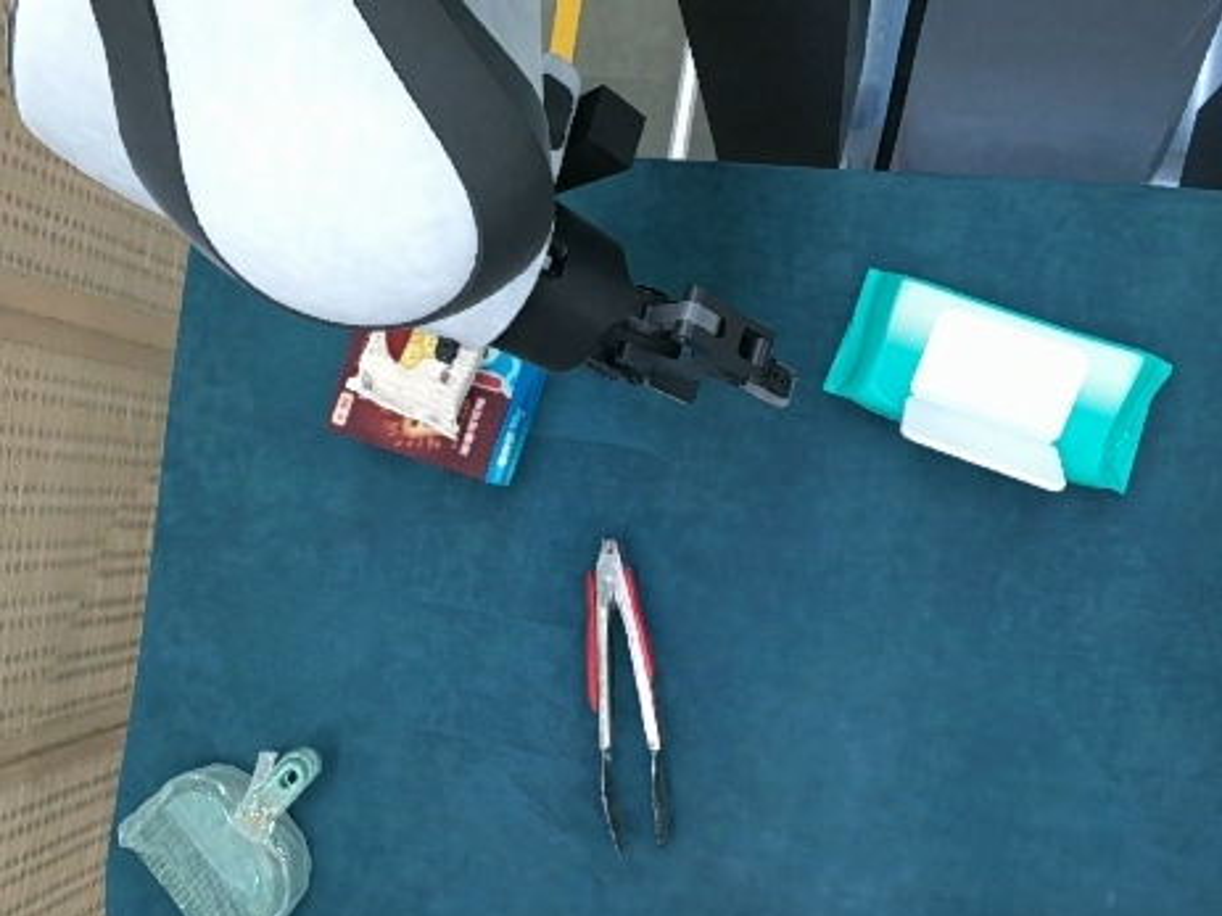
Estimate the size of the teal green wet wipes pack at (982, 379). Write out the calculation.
Real size ~ 20.4 cm
Edges: (847, 331), (1139, 436)
Size in the image = sqrt((1139 - 847)**2 + (436 - 331)**2) = 310 px
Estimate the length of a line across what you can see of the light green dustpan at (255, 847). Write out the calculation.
Real size ~ 13.4 cm
Edges: (195, 768), (296, 902)
Size in the image = sqrt((296 - 195)**2 + (902 - 768)**2) = 168 px
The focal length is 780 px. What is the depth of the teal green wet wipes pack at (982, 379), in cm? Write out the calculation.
Distance from the camera = focal length * real size / size in the image = 780 * 20.4 / 310 = 51.3 cm
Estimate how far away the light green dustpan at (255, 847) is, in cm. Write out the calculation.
Distance from the camera = focal length * real size / size in the image = 780 * 13.4 / 168 = 62.2 cm
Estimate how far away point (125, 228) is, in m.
0.99
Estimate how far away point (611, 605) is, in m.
0.59
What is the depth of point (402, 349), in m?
0.55
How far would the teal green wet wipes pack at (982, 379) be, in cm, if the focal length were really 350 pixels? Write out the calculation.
Distance from the camera = focal length * real size / size in the image = 350 * 20.4 / 310 = 23.0 cm
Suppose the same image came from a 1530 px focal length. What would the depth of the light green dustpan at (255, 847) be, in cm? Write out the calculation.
Distance from the camera = focal length * real size / size in the image = 1530 * 13.4 / 168 = 122.0 cm
